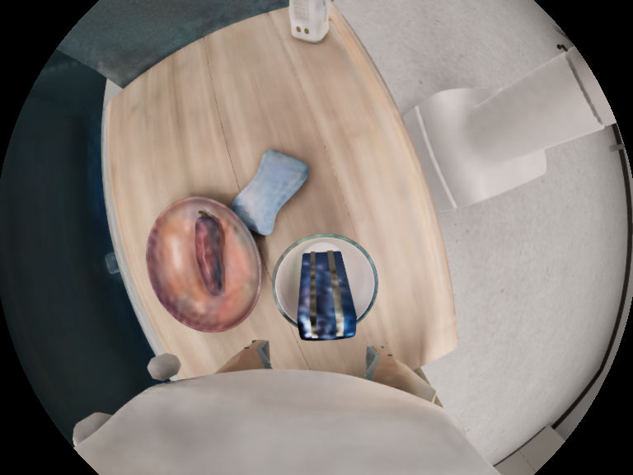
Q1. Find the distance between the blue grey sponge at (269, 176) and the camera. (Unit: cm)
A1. About 31 cm

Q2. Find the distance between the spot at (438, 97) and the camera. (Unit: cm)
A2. About 50 cm

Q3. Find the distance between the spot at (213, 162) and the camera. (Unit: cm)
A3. About 32 cm

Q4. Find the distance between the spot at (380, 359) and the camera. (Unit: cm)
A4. About 11 cm

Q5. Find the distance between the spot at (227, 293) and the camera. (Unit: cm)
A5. About 33 cm

